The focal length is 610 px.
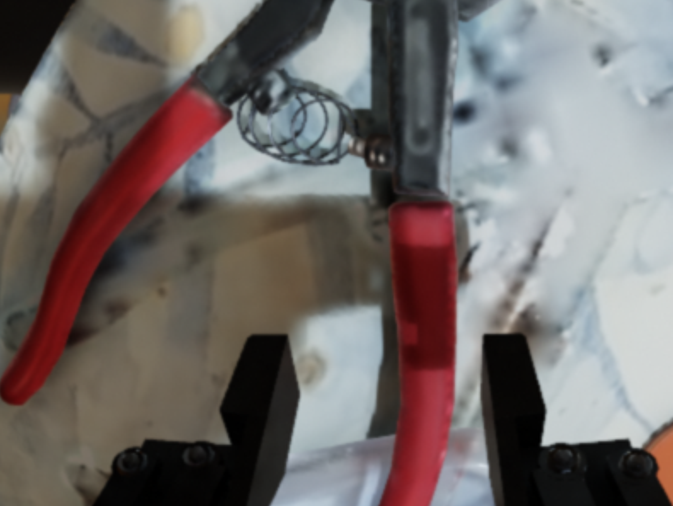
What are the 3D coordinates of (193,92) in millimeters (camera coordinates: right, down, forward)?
(-34, -37, 138)

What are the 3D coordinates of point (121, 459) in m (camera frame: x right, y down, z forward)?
(-0.032, 0.030, 0.083)

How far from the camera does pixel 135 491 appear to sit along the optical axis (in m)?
0.08

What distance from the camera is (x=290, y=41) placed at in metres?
0.13

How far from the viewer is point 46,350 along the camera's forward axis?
0.17 meters

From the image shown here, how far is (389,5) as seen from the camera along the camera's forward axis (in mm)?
124

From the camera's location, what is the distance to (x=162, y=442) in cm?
9.1

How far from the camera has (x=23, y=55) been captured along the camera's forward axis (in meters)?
0.21

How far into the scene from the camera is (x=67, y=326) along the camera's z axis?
0.542ft

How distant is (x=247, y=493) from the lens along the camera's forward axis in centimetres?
7.8

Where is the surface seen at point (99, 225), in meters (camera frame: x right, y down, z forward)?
(-0.062, -0.006, 0.152)

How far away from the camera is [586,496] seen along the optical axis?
70mm
